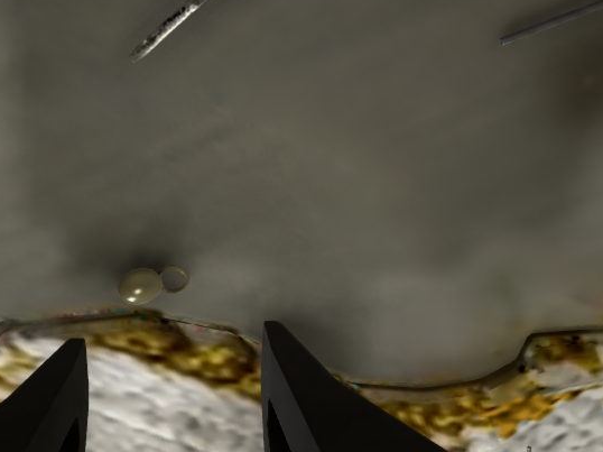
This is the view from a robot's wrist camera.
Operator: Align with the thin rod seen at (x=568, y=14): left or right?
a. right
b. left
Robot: a. right
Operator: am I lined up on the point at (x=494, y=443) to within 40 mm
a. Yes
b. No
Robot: b. No
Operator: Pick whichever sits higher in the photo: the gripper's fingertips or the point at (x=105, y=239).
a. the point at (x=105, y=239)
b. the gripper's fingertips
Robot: a. the point at (x=105, y=239)
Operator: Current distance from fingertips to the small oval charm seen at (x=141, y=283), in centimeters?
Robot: 2.3 cm
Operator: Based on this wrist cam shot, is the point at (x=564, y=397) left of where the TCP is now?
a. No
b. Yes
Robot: a. No
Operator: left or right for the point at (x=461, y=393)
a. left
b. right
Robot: b. right
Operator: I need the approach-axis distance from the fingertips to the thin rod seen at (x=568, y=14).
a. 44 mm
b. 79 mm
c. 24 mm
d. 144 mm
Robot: c. 24 mm
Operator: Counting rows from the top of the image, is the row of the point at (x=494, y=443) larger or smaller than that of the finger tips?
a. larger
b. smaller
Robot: a. larger
